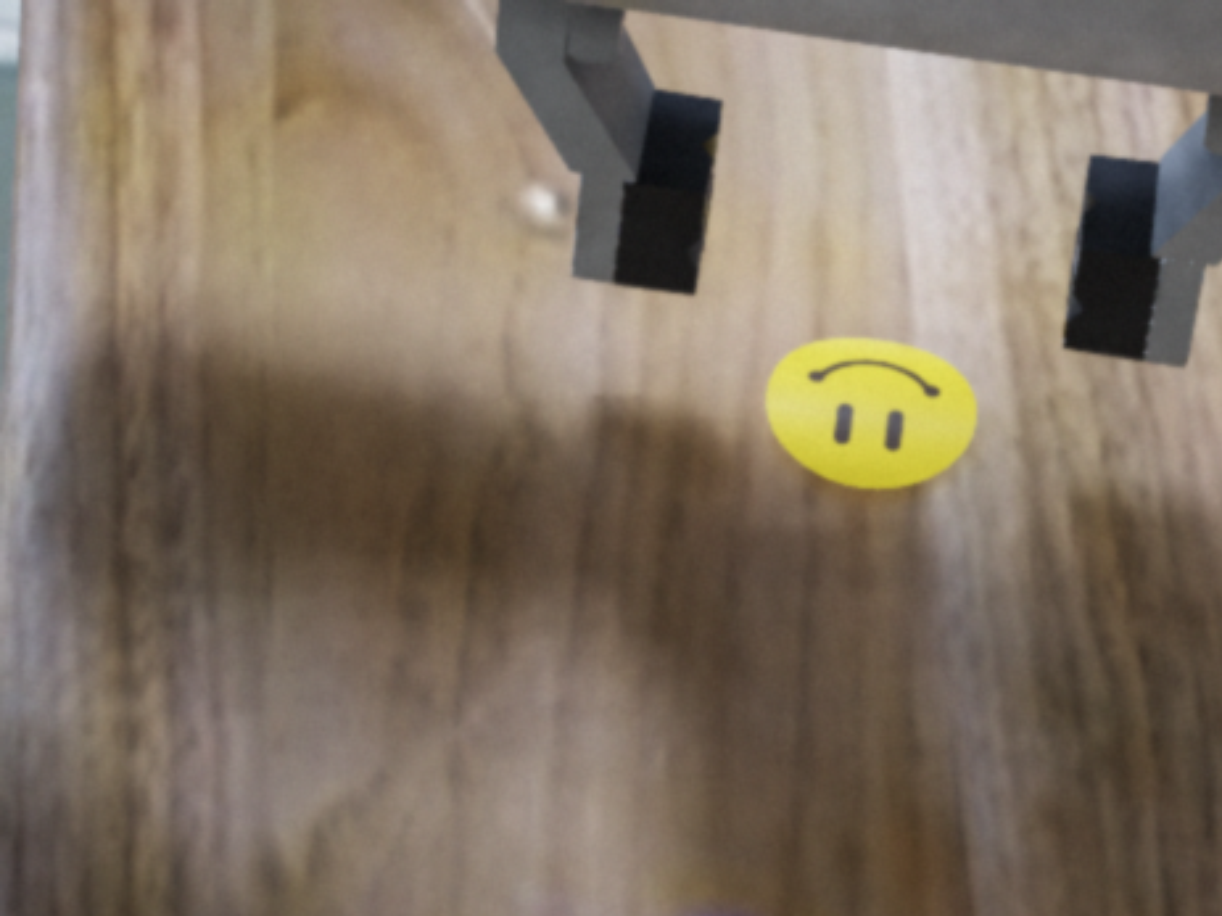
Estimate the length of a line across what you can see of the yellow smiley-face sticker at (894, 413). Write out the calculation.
Actual span ≈ 2.5 cm
Edges: (768, 413), (975, 413)
Span in pixels = 975 - 768 = 207 px
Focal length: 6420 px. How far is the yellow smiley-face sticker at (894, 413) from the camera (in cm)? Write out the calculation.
Depth = focal length · actual span / span in pixels = 6420 · 2.5 / 207 = 77.5 cm
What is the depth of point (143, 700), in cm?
71.8
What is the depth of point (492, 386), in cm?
76.3
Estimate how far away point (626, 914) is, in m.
0.702
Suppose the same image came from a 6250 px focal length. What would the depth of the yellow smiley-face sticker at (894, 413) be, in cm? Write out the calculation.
Depth = focal length · actual span / span in pixels = 6250 · 2.5 / 207 = 75.5 cm
